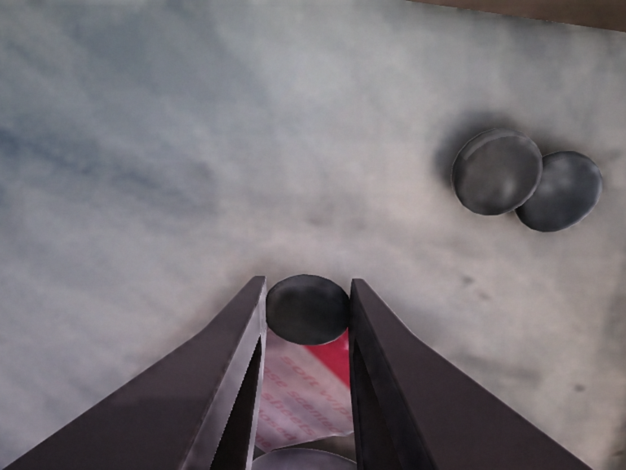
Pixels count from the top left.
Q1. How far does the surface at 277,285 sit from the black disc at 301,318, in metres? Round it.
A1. 0.01

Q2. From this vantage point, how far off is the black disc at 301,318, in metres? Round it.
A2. 0.12

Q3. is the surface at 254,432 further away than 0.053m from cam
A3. yes

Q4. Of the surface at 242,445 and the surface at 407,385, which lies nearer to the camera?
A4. surface at 407,385

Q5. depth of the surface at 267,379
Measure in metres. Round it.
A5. 0.15

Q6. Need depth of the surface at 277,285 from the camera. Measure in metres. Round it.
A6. 0.11

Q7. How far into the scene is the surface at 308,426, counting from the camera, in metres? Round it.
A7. 0.17

